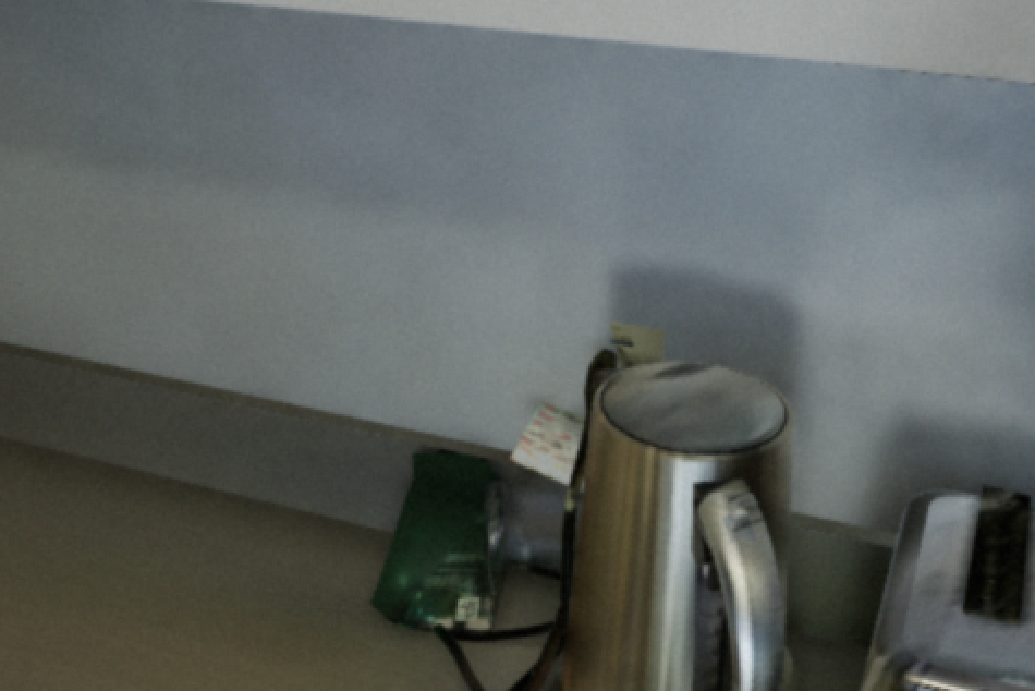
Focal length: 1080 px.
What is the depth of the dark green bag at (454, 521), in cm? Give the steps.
Physical size ≈ 14.4 cm
Opposite edges: (427, 632), (471, 455)
Size in pixels = √((471 - 427)² + (632 - 455)²) = 182 px
Depth = focal length · physical size / size in pixels = 1080 · 14.4 / 182 = 85.5 cm
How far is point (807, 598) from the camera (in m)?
0.84
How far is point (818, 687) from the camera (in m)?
0.81
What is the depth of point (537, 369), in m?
0.86
